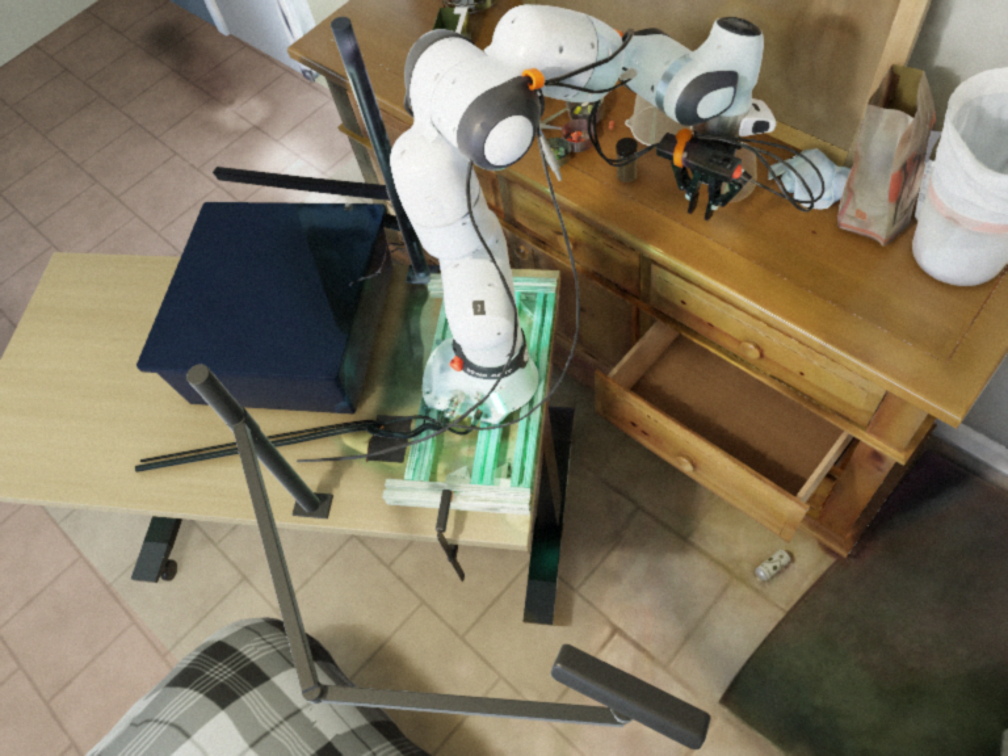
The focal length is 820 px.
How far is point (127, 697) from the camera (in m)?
2.193
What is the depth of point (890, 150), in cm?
143.4
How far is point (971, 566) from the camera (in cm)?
208.4
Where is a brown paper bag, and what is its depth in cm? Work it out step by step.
Location: (864, 211)
Endpoints: (872, 238), (916, 69)
Span in pixels = √((916 − 872)² + (238 − 69)²) = 175 px
True span ≈ 30.1 cm
Depth = focal length × true span / span in pixels = 820 × 30.1 / 175 = 141.0 cm
